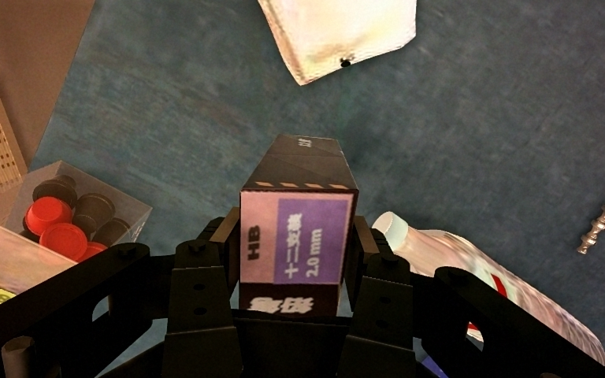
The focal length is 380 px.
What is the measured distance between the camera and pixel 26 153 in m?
1.08

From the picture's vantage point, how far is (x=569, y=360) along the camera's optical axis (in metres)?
0.08

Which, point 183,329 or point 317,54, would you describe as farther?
point 317,54

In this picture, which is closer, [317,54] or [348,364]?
[348,364]

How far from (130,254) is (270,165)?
7.0 cm

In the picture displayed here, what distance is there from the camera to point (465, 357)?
4.16 inches

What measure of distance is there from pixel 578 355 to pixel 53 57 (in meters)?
1.22

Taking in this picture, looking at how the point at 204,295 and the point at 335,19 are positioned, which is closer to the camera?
the point at 204,295

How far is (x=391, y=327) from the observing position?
2.97 inches

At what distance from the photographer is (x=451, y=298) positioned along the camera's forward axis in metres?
0.10

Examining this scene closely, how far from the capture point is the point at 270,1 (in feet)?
0.89

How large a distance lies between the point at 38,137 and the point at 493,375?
126.0 cm

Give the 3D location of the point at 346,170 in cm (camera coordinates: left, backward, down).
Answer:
(-1.8, -15.5, -0.7)

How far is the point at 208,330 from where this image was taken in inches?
2.66

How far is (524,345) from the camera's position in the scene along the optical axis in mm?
82

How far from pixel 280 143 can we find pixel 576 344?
0.31m

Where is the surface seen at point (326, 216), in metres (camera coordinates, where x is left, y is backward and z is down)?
(-0.008, -0.132, 0.009)

